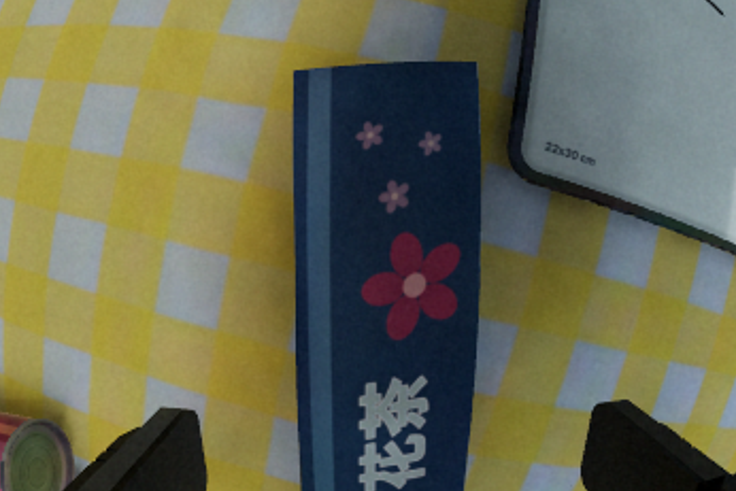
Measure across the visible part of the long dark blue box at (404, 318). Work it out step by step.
Physical size ≈ 5.0 cm
Edge pixels: (295, 318), (478, 318)
Size in the image = 478 - 295 = 183 px
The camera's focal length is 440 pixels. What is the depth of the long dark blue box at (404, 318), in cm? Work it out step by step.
Distance = focal length * physical size / size in the image = 440 * 5.0 / 183 = 12.0 cm
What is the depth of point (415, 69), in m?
0.110
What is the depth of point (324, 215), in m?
0.113
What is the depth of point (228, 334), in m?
0.155
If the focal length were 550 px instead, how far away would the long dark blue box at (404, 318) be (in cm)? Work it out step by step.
Distance = focal length * physical size / size in the image = 550 * 5.0 / 183 = 15.0 cm
